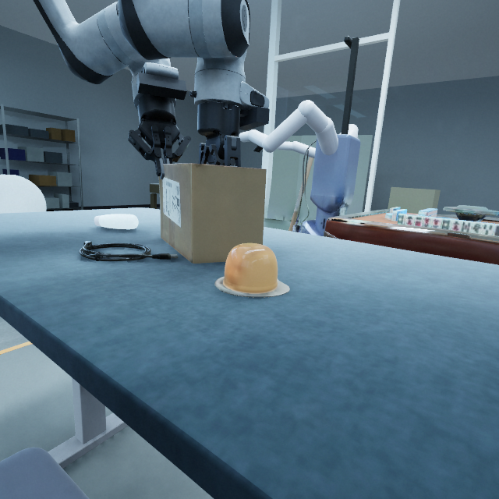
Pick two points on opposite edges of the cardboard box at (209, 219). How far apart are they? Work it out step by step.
Real size ≈ 15.7 cm
Opposite edges: (208, 262), (212, 164)
Size in pixels = √((212 − 208)² + (262 − 164)²) = 98 px
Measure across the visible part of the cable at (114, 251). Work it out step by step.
Real size ≈ 16.0 cm
Opposite edges: (79, 250), (177, 255)
Size in pixels = √((177 − 79)² + (255 − 250)²) = 98 px
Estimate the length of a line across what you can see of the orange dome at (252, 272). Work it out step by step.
Real size ≈ 7.2 cm
Opposite edges: (252, 243), (252, 297)
Size in pixels = 297 − 243 = 54 px
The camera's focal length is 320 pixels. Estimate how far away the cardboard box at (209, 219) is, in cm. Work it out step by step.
Distance from the camera = focal length × real size / size in pixels = 320 × 15.7 / 98 = 51.3 cm
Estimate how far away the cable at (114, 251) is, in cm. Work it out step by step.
Distance from the camera = focal length × real size / size in pixels = 320 × 16.0 / 98 = 52.2 cm
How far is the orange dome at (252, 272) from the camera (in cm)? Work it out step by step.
Distance from the camera = focal length × real size / size in pixels = 320 × 7.2 / 54 = 42.7 cm
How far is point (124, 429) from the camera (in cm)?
113.7
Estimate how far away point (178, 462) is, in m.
0.18
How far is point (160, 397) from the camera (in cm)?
20.7
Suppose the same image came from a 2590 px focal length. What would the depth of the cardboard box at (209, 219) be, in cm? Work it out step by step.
Distance from the camera = focal length × real size / size in pixels = 2590 × 15.7 / 98 = 414.9 cm
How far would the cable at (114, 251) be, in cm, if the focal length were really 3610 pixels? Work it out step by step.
Distance from the camera = focal length × real size / size in pixels = 3610 × 16.0 / 98 = 589.4 cm
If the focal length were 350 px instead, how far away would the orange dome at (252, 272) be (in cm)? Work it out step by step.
Distance from the camera = focal length × real size / size in pixels = 350 × 7.2 / 54 = 46.7 cm
